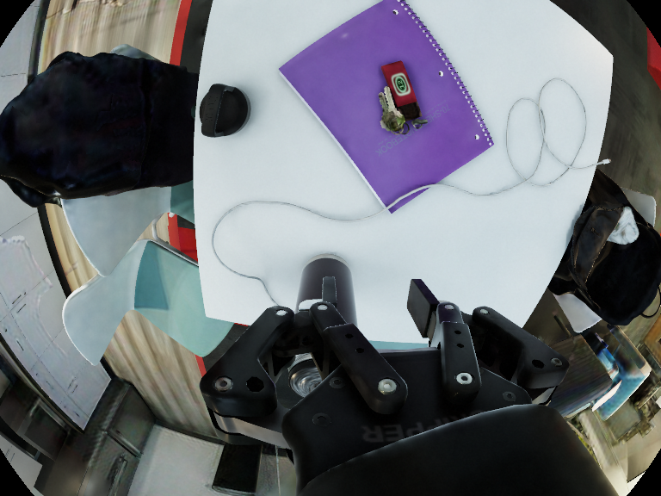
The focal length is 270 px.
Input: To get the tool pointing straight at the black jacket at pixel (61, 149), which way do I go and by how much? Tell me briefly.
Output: 40.2 centimeters to the left and 14.4 centimeters up, roughly.
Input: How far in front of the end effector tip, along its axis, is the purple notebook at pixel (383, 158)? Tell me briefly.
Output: 21.9 centimeters in the pointing direction.
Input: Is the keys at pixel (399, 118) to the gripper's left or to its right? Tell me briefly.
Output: Confirmed: right.
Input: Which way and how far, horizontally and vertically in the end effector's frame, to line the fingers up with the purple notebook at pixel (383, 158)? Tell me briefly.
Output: Move 5.2 centimeters to the right and 9.0 centimeters up.
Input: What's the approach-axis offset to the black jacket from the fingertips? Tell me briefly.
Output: Close to 10.3 centimeters.
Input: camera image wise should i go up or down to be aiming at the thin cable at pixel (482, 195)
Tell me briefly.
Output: Head up to aim at the thin cable.
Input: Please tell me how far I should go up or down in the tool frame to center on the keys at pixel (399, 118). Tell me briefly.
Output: Move 14.6 centimeters up.
